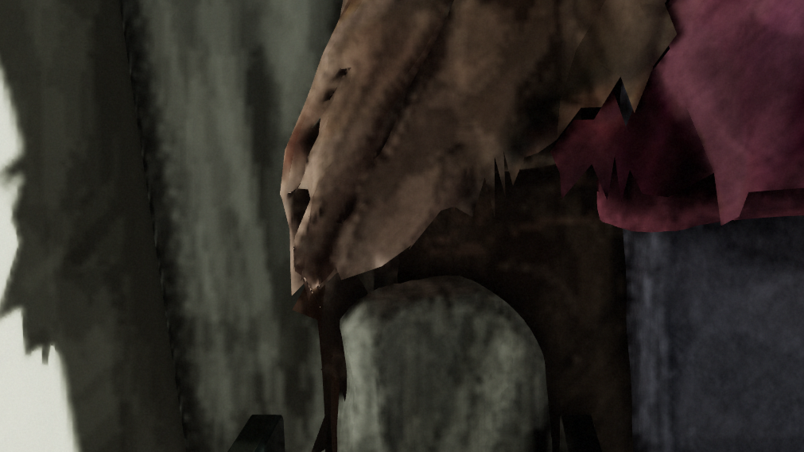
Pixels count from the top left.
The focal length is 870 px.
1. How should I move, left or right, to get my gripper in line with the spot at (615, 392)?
right
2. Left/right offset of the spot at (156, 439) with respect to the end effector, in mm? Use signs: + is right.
-71
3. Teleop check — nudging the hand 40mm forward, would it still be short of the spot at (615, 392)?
no
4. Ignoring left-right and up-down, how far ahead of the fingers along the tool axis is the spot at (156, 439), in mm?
28
